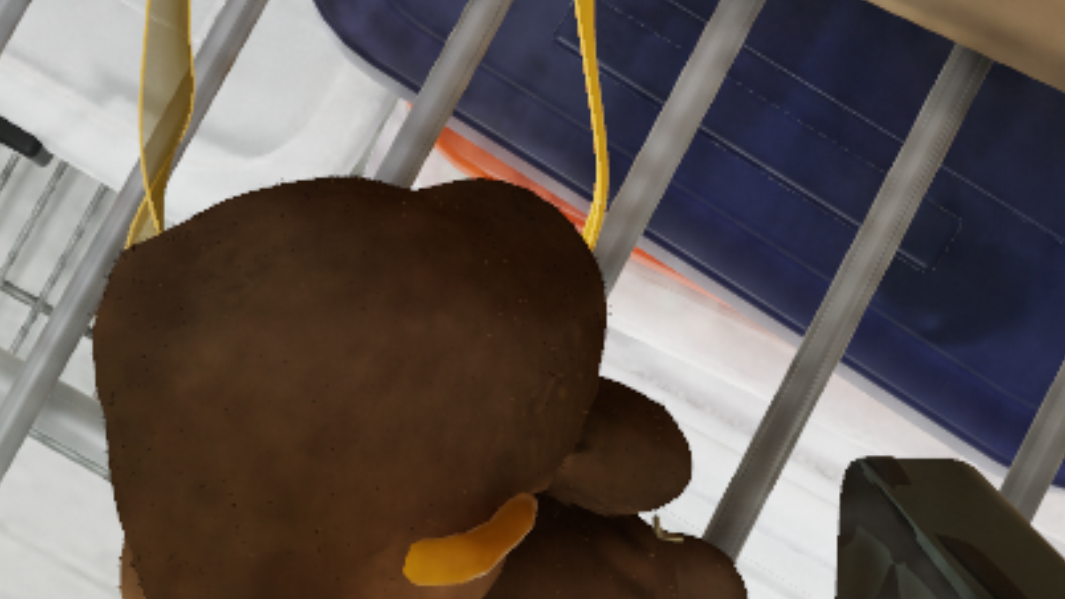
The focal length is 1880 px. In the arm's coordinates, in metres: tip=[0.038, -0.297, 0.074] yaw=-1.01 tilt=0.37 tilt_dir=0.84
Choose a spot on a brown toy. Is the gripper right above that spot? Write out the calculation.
Brown toy: pixel (446, 438)
Spot straight below the gripper: (339, 586)
Gap right in the image ≈ 0.007 m
Gap up in the image ≈ 0.010 m
Image right, in the arm's axes = (cos(yaw), sin(yaw)) = (cos(-1.01), sin(-1.01)) = (0.532, -0.847)
Image up, in the arm's axes = (-sin(yaw), cos(yaw)) = (0.847, 0.532)
Move = gap right × image right + gap up × image up = 0.007 × (0.532, -0.847) + 0.010 × (0.847, 0.532) = (0.012, -0.001) m
Goal = tip + move = (0.038, -0.297) + (0.012, -0.001) = (0.050, -0.298) m
Distance to move = √(0.012² + (-0.001)²) = 0.012 m
Lined up (within 0.02 m)? 0.012 < 0.02, so yes
